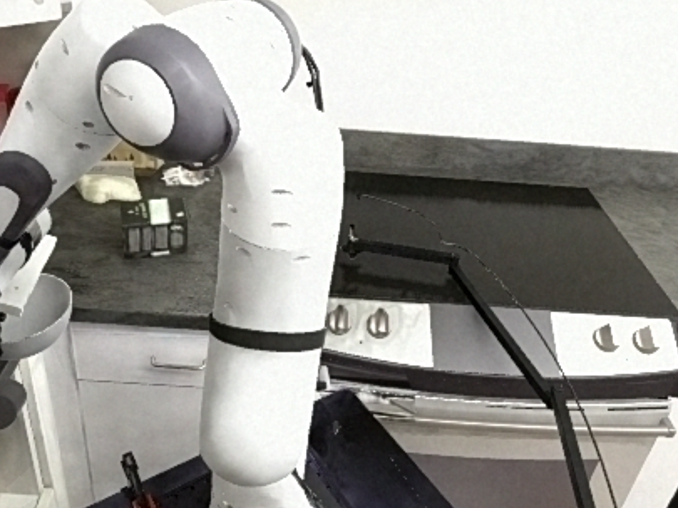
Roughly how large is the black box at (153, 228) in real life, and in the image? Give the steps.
Real span ≈ 12.8 cm
Edges: (122, 231), (187, 225)
Apparent span = sqrt((187 - 122)^2 + (231 - 225)^2) = 65 px
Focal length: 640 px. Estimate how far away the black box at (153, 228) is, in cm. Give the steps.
Distance from the camera = focal length * real span / apparent span = 640 * 12.8 / 65 = 126.0 cm
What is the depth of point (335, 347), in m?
1.183
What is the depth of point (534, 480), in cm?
132.4
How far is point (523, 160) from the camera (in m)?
1.729
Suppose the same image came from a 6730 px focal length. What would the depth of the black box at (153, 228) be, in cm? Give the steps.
Distance from the camera = focal length * real span / apparent span = 6730 * 12.8 / 65 = 1325.3 cm
